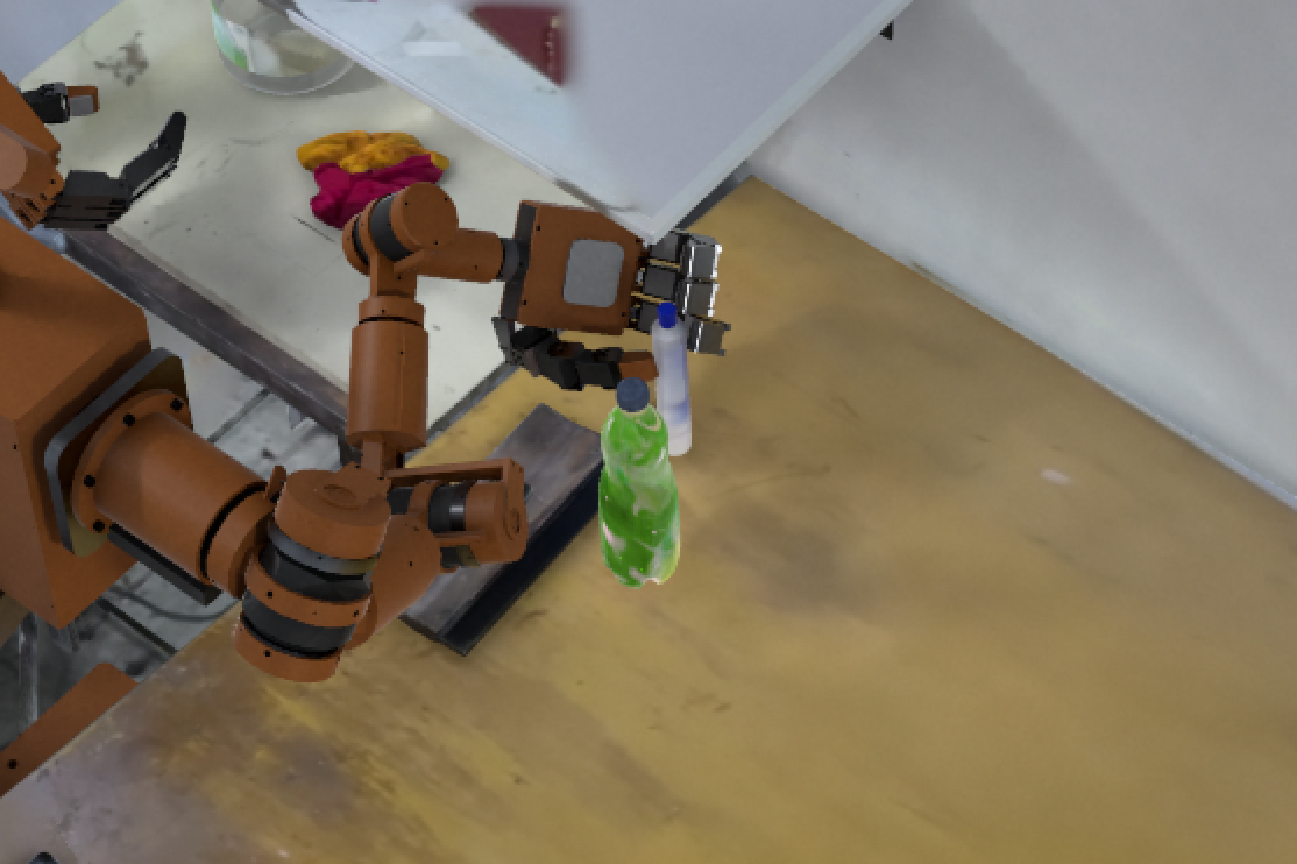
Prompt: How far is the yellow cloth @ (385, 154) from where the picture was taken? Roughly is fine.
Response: 4.8 m

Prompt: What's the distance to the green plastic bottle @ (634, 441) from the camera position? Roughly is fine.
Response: 4.3 m

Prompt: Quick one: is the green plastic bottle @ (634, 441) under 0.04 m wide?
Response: no

